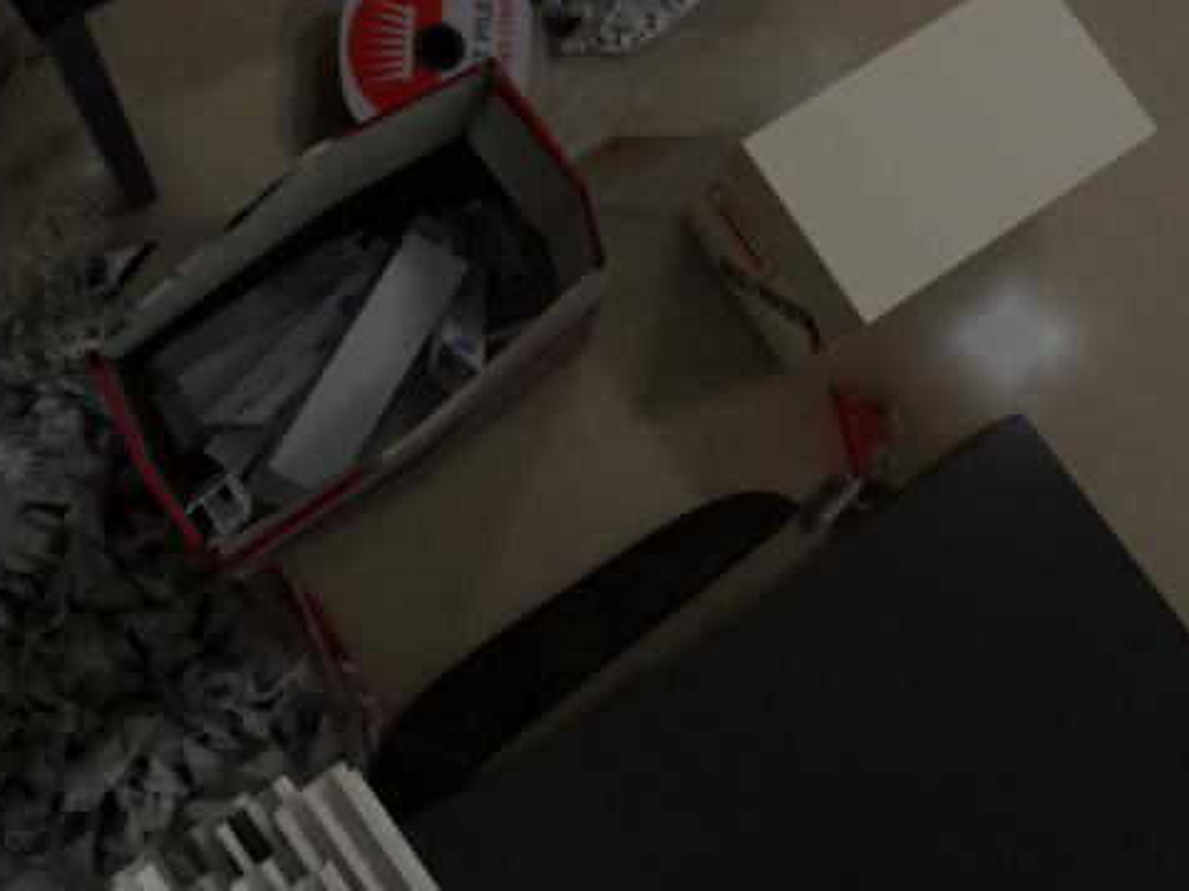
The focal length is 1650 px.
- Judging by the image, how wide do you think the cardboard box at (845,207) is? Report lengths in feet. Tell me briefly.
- To fit around the cardboard box at (845,207), the fingers should spread 0.9 feet.
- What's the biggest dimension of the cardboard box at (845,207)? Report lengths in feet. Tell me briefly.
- Taking its longest dimension, the cardboard box at (845,207) measures about 1.9 feet.
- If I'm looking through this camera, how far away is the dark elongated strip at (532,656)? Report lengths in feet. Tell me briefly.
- The dark elongated strip at (532,656) appears at a camera distance of 6.9 feet.
